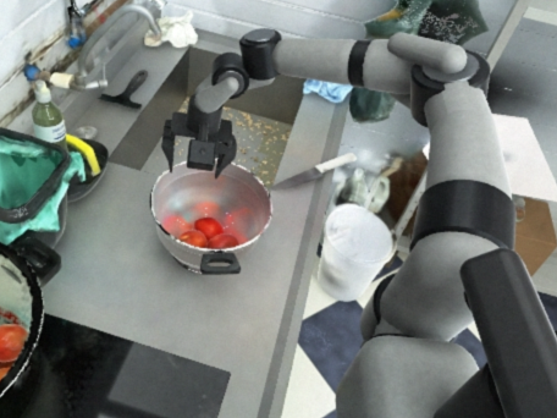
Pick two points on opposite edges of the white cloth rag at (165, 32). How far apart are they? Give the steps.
True size ≈ 16.8 cm
Edges: (143, 38), (192, 27)
Size in pixels = √((192 − 143)² + (38 − 27)²) = 50 px
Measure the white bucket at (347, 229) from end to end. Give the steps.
True size ≈ 38.5 cm
Edges: (320, 285), (378, 214)
Size in pixels = √((378 − 320)² + (285 − 214)²) = 92 px
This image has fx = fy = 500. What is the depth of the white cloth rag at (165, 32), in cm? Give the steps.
Distance from the camera = focal length × true size ÷ size in pixels = 500 × 16.8 ÷ 50 = 168.0 cm
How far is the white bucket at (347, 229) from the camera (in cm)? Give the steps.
Distance from the camera = focal length × true size ÷ size in pixels = 500 × 38.5 ÷ 92 = 209.2 cm
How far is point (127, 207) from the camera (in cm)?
111.9
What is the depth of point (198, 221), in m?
1.039
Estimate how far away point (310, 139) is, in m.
1.375
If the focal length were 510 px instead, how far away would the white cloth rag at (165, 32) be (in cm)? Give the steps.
Distance from the camera = focal length × true size ÷ size in pixels = 510 × 16.8 ÷ 50 = 171.4 cm
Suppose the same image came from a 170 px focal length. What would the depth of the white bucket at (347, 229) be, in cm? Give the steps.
Distance from the camera = focal length × true size ÷ size in pixels = 170 × 38.5 ÷ 92 = 71.1 cm
